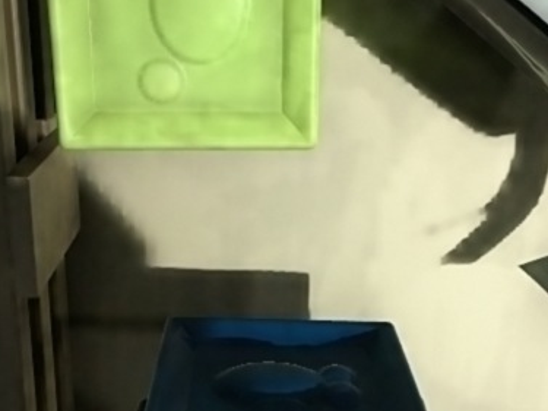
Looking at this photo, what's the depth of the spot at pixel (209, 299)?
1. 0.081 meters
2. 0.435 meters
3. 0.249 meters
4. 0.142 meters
3
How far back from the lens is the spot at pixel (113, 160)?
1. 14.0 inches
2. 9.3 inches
2
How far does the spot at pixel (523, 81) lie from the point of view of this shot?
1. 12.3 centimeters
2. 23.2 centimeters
2
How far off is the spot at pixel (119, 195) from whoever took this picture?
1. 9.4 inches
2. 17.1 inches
1
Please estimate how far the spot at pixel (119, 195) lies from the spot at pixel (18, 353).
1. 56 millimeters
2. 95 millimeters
1
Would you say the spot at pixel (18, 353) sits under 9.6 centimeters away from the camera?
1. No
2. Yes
1
